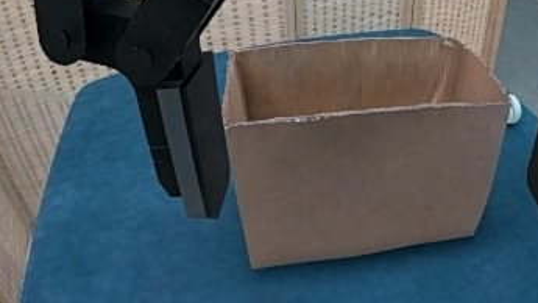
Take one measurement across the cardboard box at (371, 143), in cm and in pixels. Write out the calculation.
True size ≈ 20.4 cm
Edge pixels: (358, 39), (385, 251)
Size in pixels = √((385 - 358)² + (251 - 39)²) = 214 px
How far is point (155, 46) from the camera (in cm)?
7.5
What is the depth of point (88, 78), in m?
1.108
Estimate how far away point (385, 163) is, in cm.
34.7
